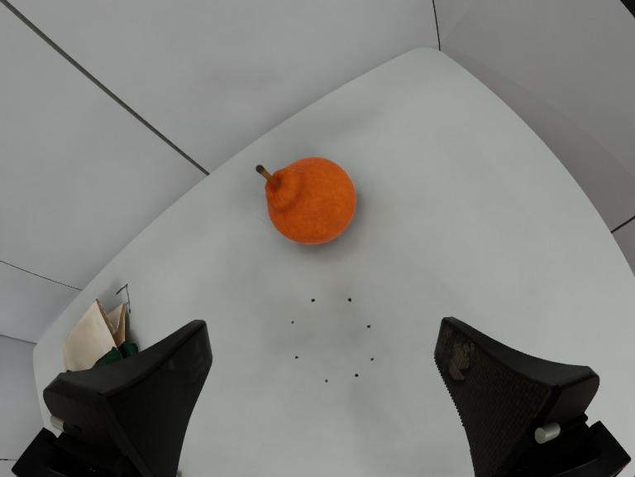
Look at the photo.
whats closer to the camera the spot at x=364, y=449 or the spot at x=265, y=342
Answer in a sentence.
Answer: Comparing how far the spot at x=364, y=449 and the spot at x=265, y=342 are from the camera, the nearer is the spot at x=364, y=449.
Depth reading at the orange @ x=301, y=195 in m? Answer in a sentence.
Answer: Along the camera's viewing axis, the orange @ x=301, y=195 is 0.228 meters out.
How far back from the lens is the spot at x=376, y=249 in m? Answer in a sentence.
Answer: The depth of the spot at x=376, y=249 is 0.268 meters.
From where the camera is, is the spot at x=273, y=161 the more distant one compared to the spot at x=579, y=253? Return a boolean.
Answer: true
Distance from the orange @ x=301, y=195 to the spot at x=265, y=342 in m? Answer in a sentence.
Answer: The Euclidean distance from the spot at x=265, y=342 to the orange @ x=301, y=195 measures 0.154 meters.
Distance of the spot at x=579, y=253 relative to the spot at x=58, y=204 in m? Answer in a sentence.
Answer: The vector from the spot at x=58, y=204 to the spot at x=579, y=253 has a length of 0.629 meters.
From where the camera is, is the spot at x=59, y=149 the more distant one compared to the spot at x=58, y=204? Return a boolean.
Answer: false
